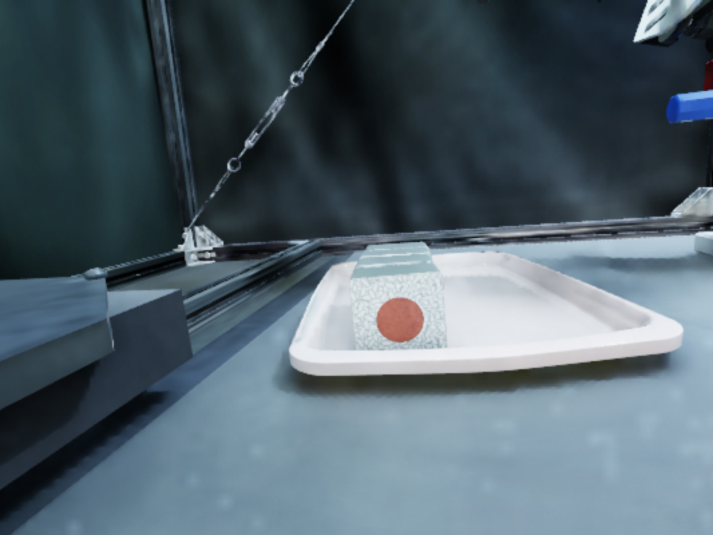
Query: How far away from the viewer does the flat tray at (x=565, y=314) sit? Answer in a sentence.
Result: The z-distance from the camera to the flat tray at (x=565, y=314) is 19.7 cm.
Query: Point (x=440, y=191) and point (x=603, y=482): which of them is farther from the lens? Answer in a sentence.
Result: Between point (x=440, y=191) and point (x=603, y=482), the more distant from the lens is point (x=440, y=191).
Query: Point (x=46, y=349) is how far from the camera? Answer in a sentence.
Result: Relative to the camera, point (x=46, y=349) sits at a depth of 8.4 cm.
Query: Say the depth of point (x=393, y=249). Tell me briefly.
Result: The camera sees point (x=393, y=249) at a depth of 21.6 cm.
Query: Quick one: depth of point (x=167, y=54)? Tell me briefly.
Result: The camera is separated from point (x=167, y=54) by 46.7 cm.
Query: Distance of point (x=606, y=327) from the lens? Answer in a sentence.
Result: Relative to the camera, point (x=606, y=327) sits at a depth of 17.7 cm.
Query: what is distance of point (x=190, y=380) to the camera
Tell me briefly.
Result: By my estimate, point (x=190, y=380) is 16.6 cm from the camera.
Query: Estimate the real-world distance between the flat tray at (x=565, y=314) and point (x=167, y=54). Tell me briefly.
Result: The flat tray at (x=565, y=314) and point (x=167, y=54) are 51.0 cm apart.
